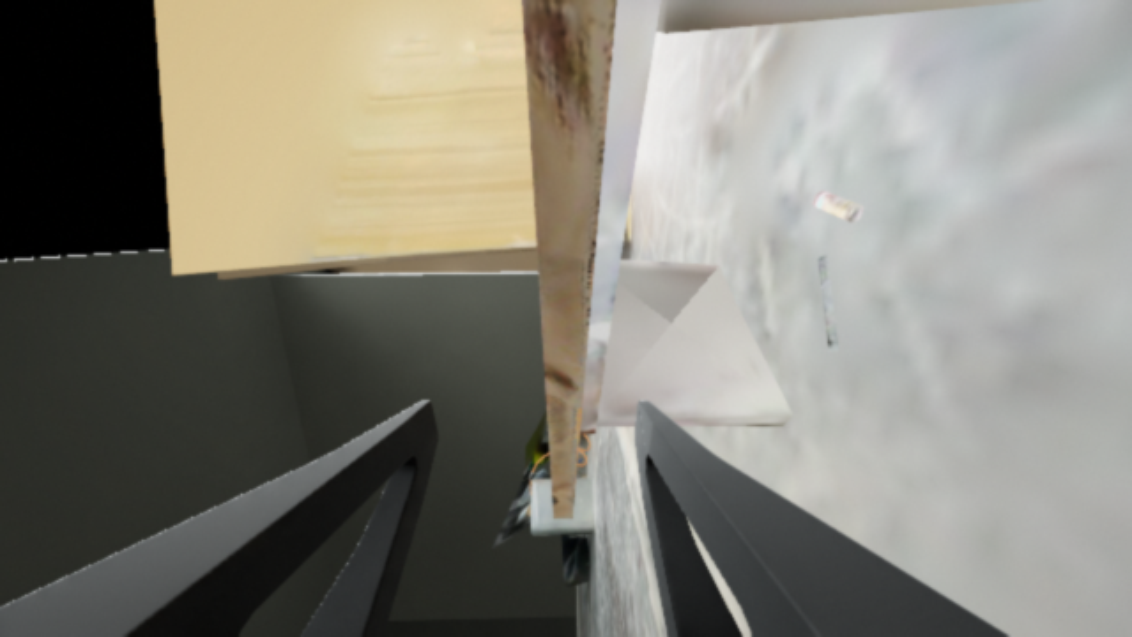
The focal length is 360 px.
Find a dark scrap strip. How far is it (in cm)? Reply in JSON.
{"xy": [825, 262], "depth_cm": 28.5}
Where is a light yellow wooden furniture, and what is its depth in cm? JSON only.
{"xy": [581, 80], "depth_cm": 8.1}
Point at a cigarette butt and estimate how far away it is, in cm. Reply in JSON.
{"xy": [853, 211], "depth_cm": 25.1}
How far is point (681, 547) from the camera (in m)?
0.080
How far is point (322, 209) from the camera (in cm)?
101.5
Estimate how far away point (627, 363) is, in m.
0.357
